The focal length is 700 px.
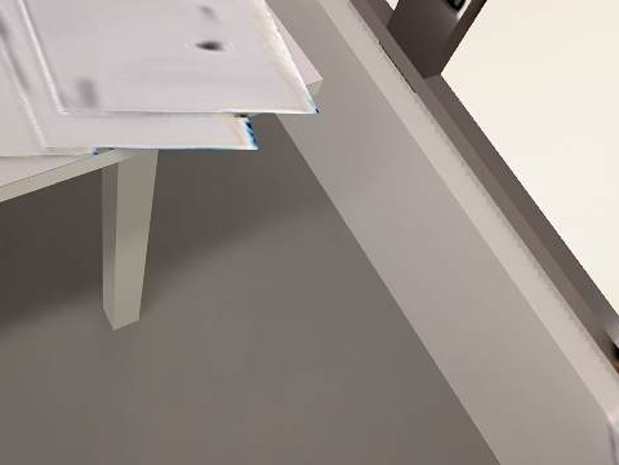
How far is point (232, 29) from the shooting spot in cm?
74.4

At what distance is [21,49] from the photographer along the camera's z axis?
26.25 inches

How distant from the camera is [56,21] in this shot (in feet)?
2.26

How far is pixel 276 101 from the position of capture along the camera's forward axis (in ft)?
2.35

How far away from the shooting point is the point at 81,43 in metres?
0.69

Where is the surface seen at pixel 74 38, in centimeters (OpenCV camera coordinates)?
(-22.9, -18.9, 68.6)

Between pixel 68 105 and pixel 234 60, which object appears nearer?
pixel 68 105

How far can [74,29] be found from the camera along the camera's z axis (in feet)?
2.27

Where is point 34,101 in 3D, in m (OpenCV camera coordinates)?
(-0.251, -0.119, 0.644)

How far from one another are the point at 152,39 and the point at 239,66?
0.09 meters

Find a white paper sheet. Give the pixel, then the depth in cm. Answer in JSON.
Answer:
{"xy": [4, 21], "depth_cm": 67.6}

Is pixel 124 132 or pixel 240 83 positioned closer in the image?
pixel 124 132

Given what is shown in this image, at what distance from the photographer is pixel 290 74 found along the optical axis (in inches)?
29.10

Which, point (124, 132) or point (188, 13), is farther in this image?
point (188, 13)

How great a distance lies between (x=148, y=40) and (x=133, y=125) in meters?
0.10

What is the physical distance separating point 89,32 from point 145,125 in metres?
0.12

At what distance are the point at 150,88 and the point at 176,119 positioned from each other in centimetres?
4.0

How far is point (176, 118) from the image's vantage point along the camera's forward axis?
67.7 centimetres
